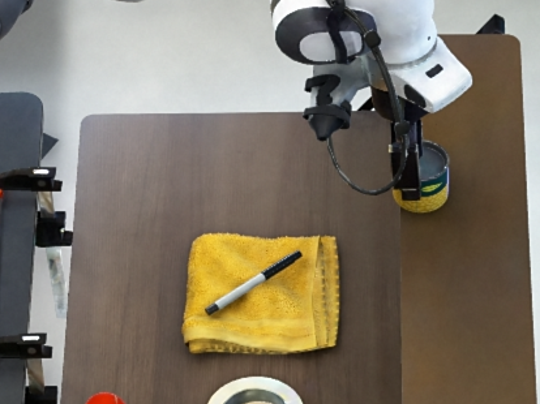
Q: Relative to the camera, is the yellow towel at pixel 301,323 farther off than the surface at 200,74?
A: No.
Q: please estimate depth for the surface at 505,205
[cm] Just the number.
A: 413
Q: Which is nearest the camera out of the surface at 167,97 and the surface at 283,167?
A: surface at 283,167
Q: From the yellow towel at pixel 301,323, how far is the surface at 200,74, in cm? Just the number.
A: 136
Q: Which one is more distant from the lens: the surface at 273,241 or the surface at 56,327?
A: surface at 56,327
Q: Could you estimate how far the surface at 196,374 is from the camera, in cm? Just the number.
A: 414
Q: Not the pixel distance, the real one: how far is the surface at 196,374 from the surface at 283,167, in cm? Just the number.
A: 35
